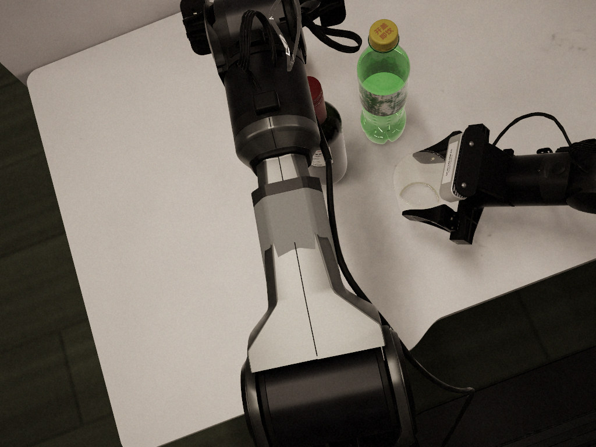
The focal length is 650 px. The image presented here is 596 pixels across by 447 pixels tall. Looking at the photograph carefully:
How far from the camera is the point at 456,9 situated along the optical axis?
0.950 m

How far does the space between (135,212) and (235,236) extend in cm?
15.1

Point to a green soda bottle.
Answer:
[378, 75]

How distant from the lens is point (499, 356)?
1.530 metres

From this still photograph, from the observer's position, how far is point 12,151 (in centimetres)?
183.7

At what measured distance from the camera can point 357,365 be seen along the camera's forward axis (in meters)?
0.371

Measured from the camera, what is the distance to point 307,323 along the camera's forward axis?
0.376 m

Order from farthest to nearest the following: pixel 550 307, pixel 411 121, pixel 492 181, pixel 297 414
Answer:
pixel 550 307 → pixel 411 121 → pixel 492 181 → pixel 297 414

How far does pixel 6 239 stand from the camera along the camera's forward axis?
1.767 metres

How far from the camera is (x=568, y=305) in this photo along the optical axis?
154.1cm

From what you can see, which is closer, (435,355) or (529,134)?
(529,134)

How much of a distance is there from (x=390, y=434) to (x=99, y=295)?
600mm

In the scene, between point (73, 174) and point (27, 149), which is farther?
point (27, 149)

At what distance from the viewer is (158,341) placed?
0.873m

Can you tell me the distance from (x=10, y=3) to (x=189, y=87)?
0.261 m

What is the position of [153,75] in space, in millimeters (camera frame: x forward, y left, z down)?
(983, 219, -223)

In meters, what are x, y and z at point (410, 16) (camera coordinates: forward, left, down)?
(0.956, -0.165, -0.305)

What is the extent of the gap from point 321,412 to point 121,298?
0.587 metres
